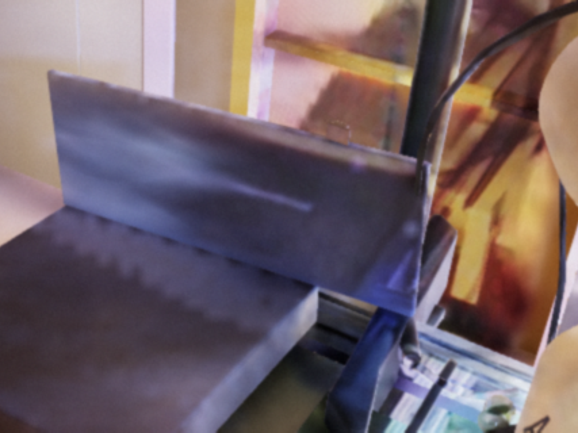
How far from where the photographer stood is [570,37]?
123.6cm

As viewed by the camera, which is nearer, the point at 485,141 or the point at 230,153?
the point at 230,153

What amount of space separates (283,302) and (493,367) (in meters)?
0.197

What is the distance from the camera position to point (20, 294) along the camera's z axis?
815 mm

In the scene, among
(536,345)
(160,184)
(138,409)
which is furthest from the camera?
(536,345)

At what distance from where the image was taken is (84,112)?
0.878m

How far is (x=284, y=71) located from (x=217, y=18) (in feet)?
0.484

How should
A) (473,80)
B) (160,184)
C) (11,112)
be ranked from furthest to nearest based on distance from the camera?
(11,112) > (473,80) > (160,184)

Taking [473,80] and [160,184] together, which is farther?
[473,80]

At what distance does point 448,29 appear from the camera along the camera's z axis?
731 mm

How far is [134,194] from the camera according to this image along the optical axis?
89.3 centimetres

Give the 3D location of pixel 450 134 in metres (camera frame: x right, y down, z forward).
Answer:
(0.245, -0.125, 1.382)

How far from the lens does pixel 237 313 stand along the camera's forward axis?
2.599 feet

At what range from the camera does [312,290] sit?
2.707 feet

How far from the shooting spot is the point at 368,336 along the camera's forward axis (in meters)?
0.774

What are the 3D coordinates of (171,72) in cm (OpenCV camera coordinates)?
(-20.3, -24.9, 156.9)

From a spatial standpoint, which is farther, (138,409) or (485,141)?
(485,141)

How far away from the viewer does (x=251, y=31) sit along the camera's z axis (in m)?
1.472

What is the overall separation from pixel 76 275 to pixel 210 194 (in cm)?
14.5

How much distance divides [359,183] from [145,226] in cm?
25.6

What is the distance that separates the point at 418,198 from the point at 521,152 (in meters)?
0.666

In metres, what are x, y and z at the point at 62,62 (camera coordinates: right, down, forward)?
(-0.414, -0.281, 1.666)

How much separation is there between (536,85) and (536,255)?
0.279m
